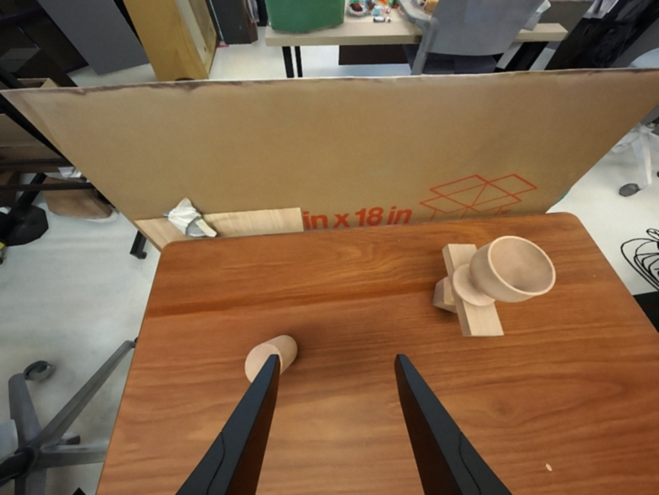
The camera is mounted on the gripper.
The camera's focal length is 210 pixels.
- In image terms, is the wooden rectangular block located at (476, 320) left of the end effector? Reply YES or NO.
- NO
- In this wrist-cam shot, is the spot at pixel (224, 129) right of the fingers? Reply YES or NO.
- NO
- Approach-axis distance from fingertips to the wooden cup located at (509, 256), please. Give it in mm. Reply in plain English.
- 85 mm or so.
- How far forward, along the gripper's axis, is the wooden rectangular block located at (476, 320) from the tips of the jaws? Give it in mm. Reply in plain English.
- The wooden rectangular block located at (476, 320): 66 mm.
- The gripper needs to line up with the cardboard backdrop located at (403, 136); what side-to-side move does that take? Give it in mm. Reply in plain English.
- Probably 74 mm right.
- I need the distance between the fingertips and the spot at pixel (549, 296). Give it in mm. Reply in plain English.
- roughly 307 mm
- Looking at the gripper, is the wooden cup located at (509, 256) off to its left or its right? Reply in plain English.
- Should be right.
